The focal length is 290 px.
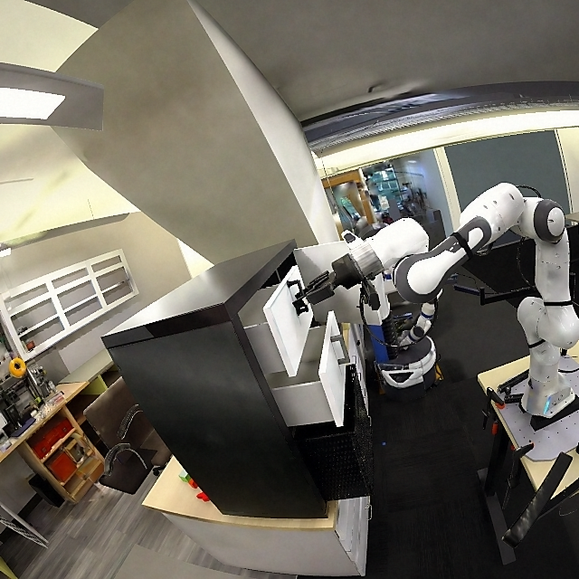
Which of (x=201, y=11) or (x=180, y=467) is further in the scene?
(x=180, y=467)

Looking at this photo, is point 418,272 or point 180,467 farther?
point 180,467

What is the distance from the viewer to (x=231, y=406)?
0.608 meters

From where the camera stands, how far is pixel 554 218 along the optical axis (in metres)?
0.459

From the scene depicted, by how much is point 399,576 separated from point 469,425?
118.6 centimetres

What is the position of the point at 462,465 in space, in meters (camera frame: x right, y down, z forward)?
(1.117, 1.134, 1.401)

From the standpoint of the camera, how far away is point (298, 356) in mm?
650

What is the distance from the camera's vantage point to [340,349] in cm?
83.8

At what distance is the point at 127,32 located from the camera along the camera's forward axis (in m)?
0.706

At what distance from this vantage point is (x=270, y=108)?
1.551 m

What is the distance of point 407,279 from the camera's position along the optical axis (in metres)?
0.535

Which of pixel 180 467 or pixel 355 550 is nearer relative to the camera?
pixel 355 550

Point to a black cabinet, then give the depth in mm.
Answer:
(223, 396), 602 mm

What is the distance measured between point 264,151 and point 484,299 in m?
1.167

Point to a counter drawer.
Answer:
(361,553)

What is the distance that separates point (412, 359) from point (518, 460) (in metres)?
1.549

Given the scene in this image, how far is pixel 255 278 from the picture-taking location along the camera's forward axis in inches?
27.52

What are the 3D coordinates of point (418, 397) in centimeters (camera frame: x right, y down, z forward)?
(107.7, 90.3, 215.2)

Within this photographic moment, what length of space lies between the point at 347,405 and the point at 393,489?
1.076 metres
